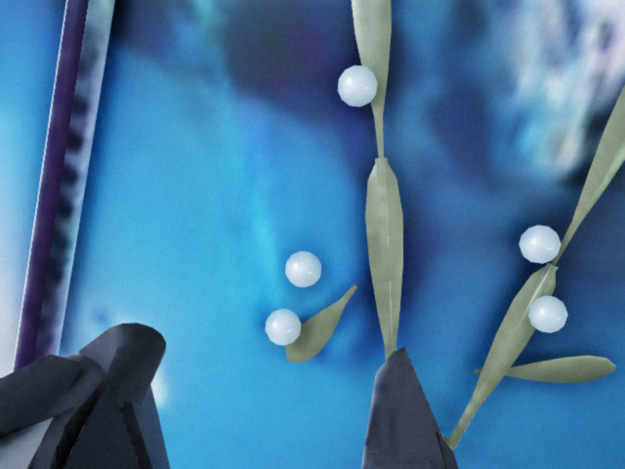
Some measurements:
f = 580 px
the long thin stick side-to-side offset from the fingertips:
5.8 cm left.
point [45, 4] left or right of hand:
Left.
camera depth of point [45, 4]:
14.7 cm.
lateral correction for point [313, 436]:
0.8 cm right.
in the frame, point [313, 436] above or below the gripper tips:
Below.
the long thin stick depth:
14.8 cm.
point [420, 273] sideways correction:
3.8 cm right.
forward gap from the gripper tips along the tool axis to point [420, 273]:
4.9 cm.
